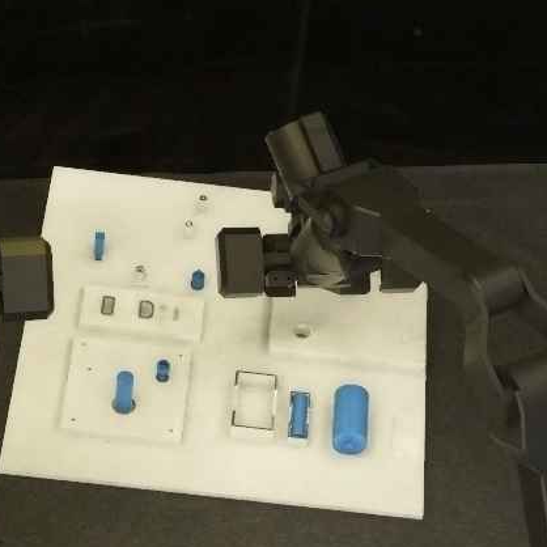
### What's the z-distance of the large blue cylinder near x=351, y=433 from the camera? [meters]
1.93

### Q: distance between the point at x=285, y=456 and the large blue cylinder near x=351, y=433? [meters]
0.07

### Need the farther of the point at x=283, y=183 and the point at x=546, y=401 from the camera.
point at x=283, y=183

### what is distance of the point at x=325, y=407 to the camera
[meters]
1.99

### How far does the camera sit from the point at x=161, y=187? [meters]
2.16

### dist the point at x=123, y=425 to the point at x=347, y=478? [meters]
0.21

